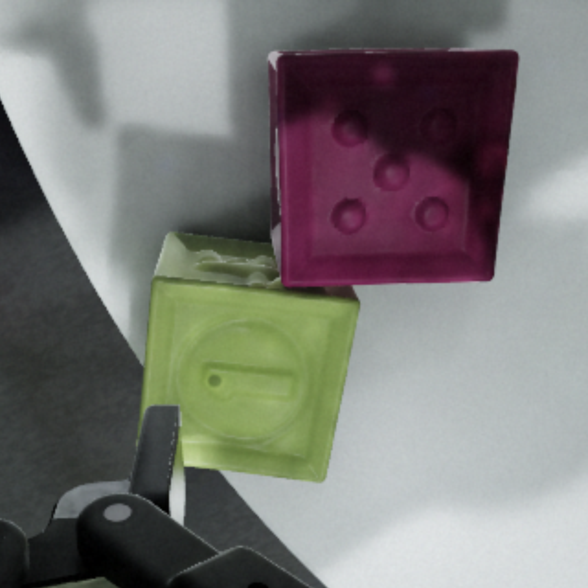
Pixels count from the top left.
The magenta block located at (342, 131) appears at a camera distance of 17.9 cm.
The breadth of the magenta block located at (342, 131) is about 6.0 cm.
